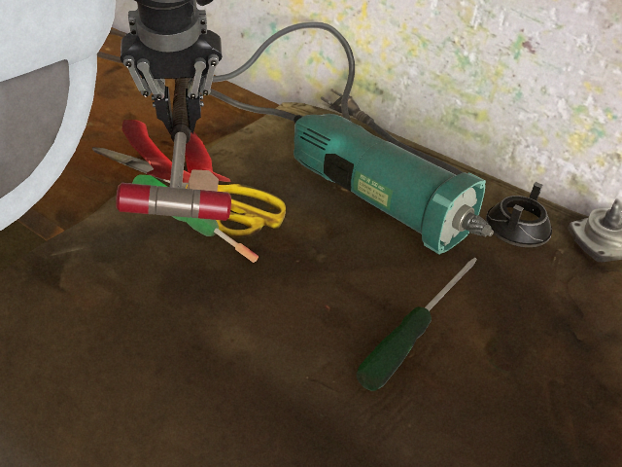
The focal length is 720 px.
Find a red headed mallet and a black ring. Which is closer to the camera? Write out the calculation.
Red headed mallet: at (218, 208), depth: about 63.9 cm
Black ring: at (516, 235), depth: about 72.9 cm
Depths: 63.9 < 72.9
Closer: red headed mallet
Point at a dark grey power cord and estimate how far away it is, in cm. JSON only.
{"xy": [351, 75], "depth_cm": 86.3}
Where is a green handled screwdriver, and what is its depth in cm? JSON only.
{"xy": [396, 350], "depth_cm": 58.0}
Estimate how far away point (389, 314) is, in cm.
64.3
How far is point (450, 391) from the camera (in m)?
0.583
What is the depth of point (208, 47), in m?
0.659
